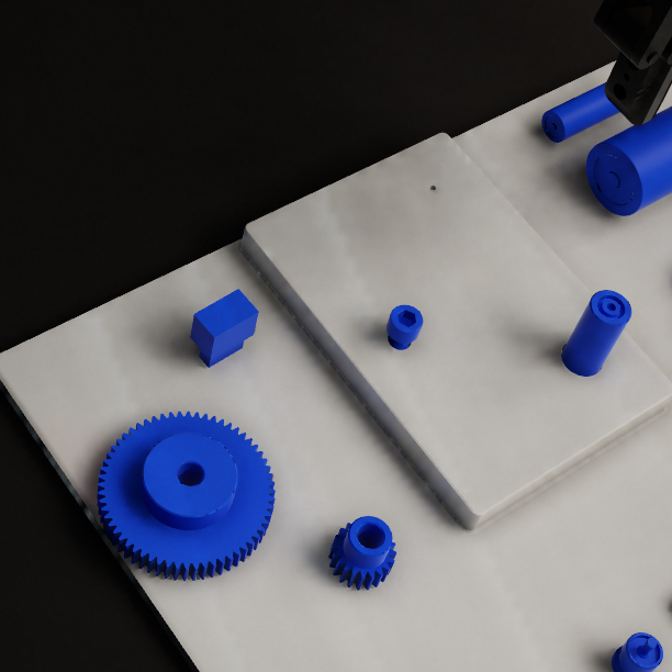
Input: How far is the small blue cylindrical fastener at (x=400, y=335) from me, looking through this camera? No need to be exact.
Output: About 57 centimeters.
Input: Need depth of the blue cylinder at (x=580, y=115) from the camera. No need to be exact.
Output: About 66 centimeters.
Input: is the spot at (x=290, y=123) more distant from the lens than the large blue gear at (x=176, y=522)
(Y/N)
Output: Y.
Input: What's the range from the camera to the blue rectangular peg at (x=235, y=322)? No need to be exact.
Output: About 56 centimeters.
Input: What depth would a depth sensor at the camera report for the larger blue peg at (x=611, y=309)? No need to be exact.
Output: About 57 centimeters.
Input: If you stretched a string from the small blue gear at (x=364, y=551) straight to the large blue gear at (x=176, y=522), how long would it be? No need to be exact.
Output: About 7 centimeters.
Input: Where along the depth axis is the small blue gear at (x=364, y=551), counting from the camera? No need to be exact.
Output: About 52 centimeters.
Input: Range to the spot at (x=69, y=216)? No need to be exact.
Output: About 61 centimeters.
